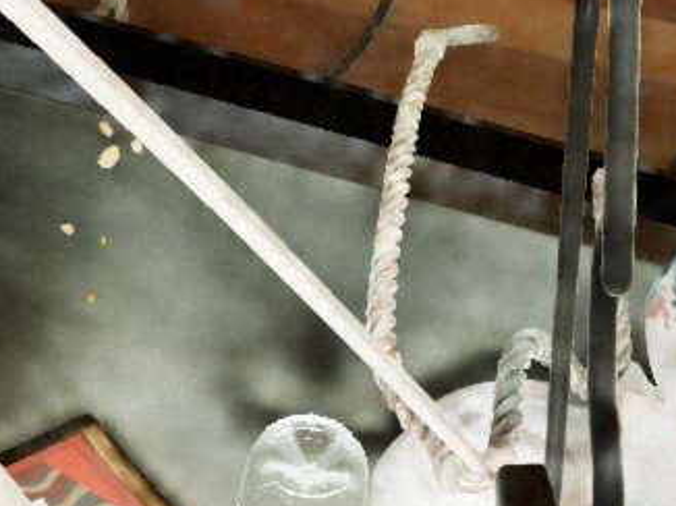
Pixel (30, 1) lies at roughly 21.2 centimetres from the camera.
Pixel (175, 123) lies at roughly 49.0 centimetres from the camera.
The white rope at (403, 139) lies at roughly 49.5 centimetres from the camera.
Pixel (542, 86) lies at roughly 92.1 centimetres from the camera.
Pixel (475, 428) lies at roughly 50.0 centimetres from the camera.
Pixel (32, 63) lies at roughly 50.8 centimetres from the camera.
